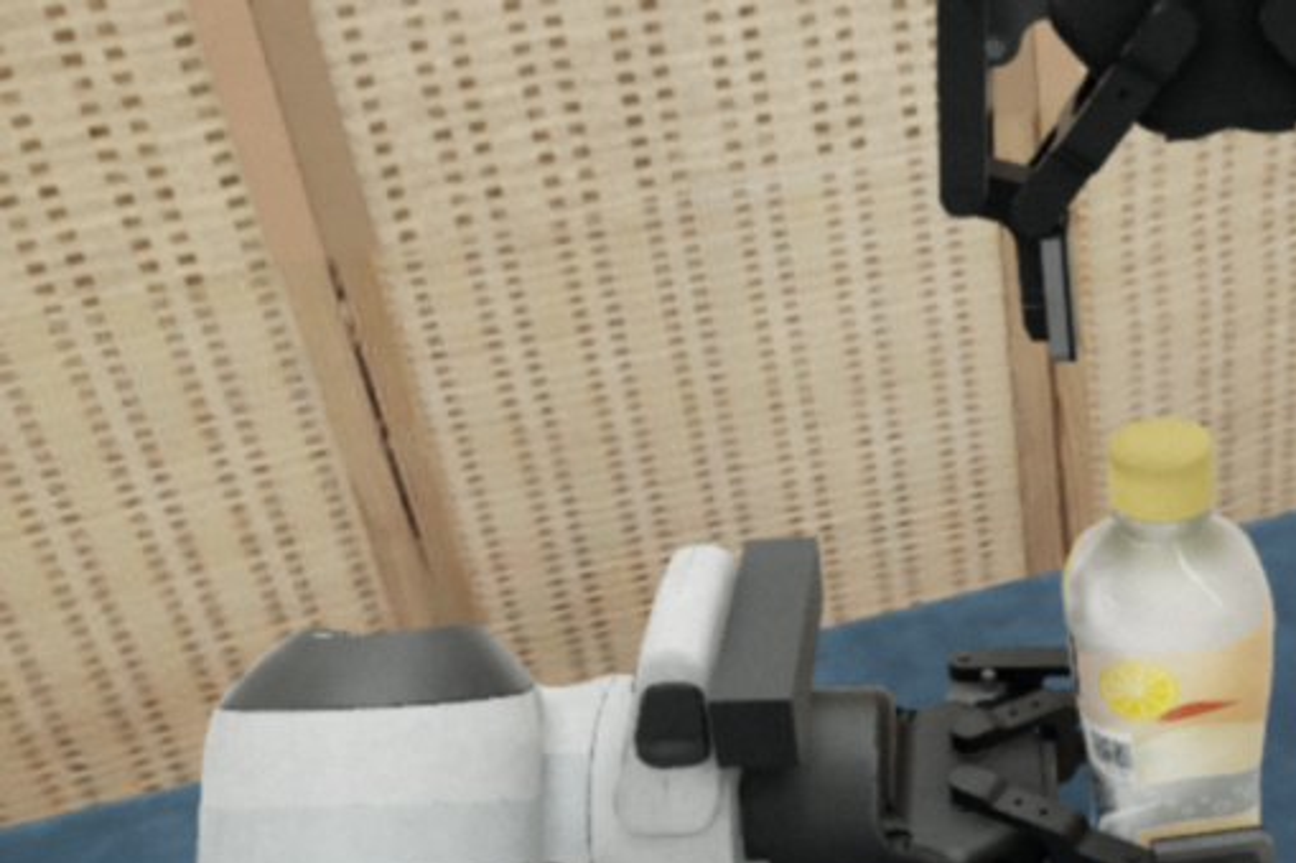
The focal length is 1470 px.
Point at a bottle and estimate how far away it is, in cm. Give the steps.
Pixel: (1205, 642)
Opposite edges: (1074, 683), (1272, 661)
Span in the image = sqrt((1272 - 1074)^2 + (683 - 661)^2) = 199 px
True span ≈ 5.8 cm
Depth = focal length * true span / span in the image = 1470 * 5.8 / 199 = 42.8 cm
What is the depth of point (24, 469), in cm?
96.8
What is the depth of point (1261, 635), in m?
0.425
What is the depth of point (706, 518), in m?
1.126
